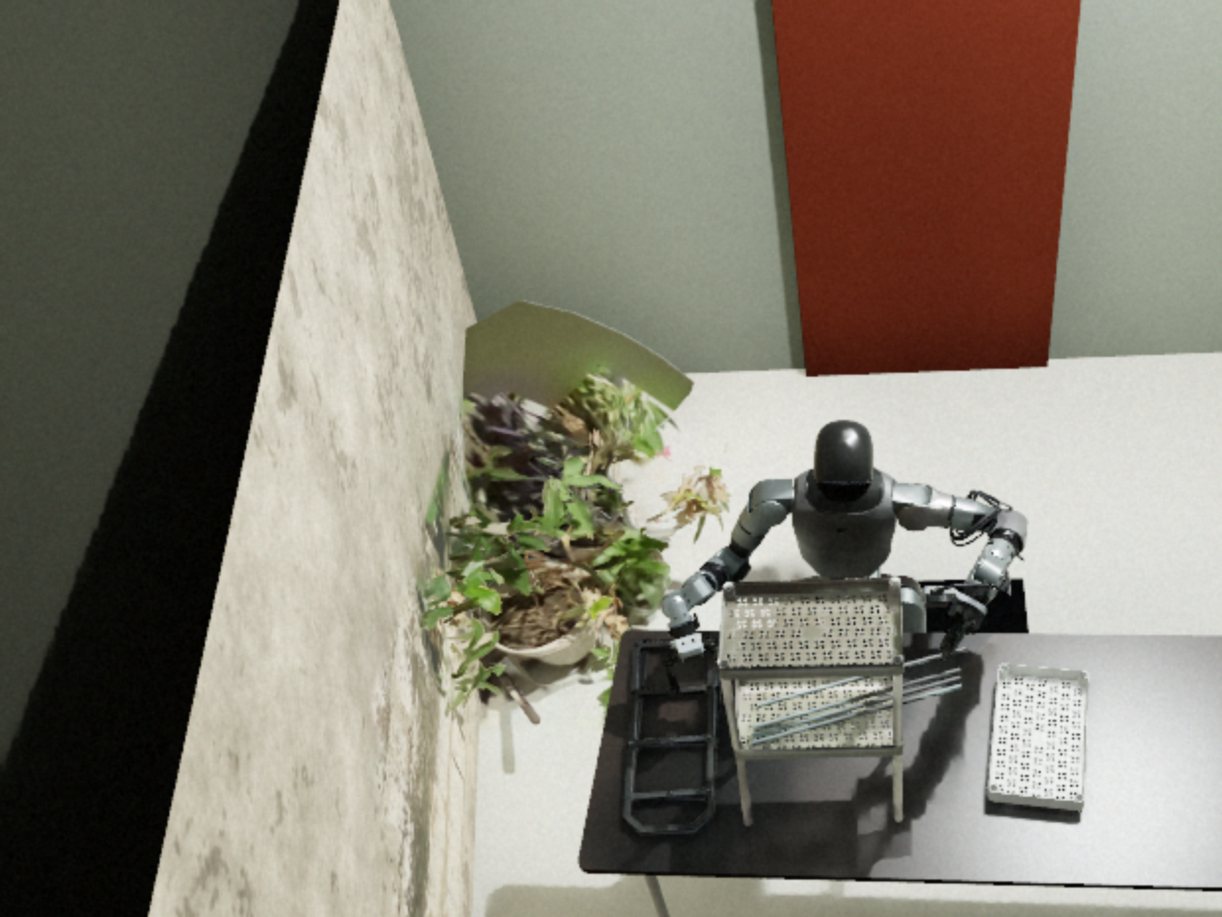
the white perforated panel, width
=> Approx. 0.18 m.
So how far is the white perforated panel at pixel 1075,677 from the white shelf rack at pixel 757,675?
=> Approx. 0.82 m.
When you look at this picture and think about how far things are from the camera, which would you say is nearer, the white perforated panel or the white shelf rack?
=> The white shelf rack.
